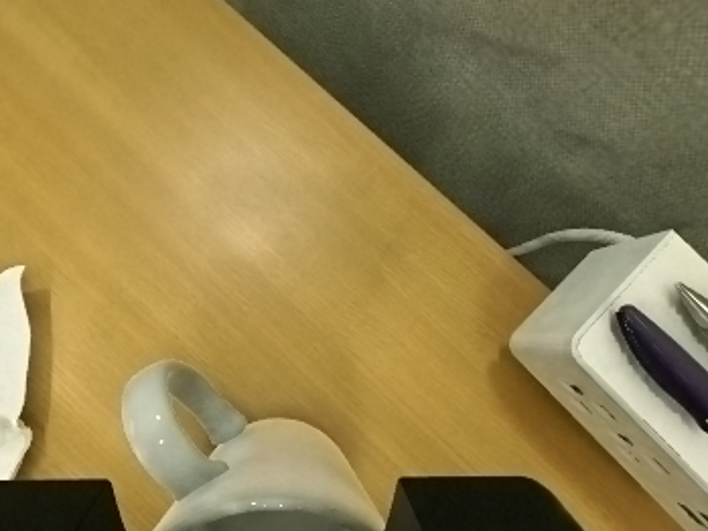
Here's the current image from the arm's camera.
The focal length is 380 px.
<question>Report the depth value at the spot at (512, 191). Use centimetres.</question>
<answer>35 centimetres</answer>
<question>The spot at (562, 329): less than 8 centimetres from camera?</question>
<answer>No</answer>
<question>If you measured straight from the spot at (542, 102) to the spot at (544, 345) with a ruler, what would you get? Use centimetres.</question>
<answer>18 centimetres</answer>
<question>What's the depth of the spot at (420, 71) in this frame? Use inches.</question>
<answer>13 inches</answer>
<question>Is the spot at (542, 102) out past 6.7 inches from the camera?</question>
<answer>Yes</answer>
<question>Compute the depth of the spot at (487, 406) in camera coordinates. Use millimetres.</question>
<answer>230 millimetres</answer>
